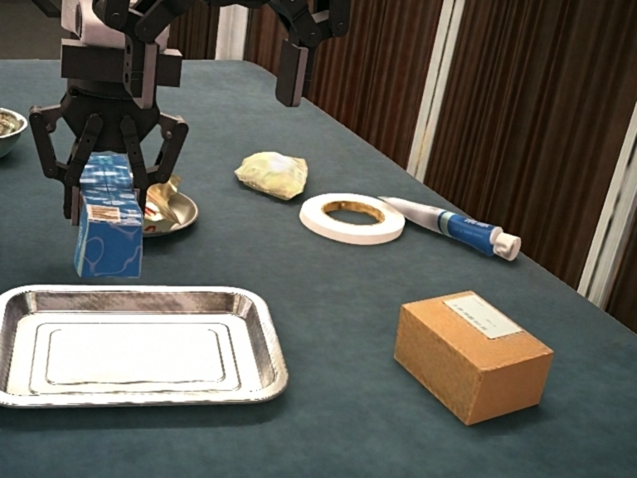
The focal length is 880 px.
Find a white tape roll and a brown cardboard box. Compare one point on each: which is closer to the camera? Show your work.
White tape roll: at (350, 234), depth ≈ 102.6 cm
Brown cardboard box: at (472, 380), depth ≈ 72.9 cm
Comparison: 72.9 < 102.6
Answer: brown cardboard box
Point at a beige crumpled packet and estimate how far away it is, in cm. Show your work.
Position in the image: (287, 180)
Edges: (240, 166), (305, 182)
Span in pixels = √((305 - 240)² + (182 - 166)²) = 67 px
Actual span ≈ 9.2 cm
Distance from the camera = focal length × actual span / span in pixels = 880 × 9.2 / 67 = 120.8 cm
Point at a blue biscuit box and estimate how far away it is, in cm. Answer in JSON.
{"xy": [107, 221], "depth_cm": 69.9}
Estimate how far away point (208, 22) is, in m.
1.799
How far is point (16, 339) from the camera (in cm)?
76.6
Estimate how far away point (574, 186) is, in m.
1.104
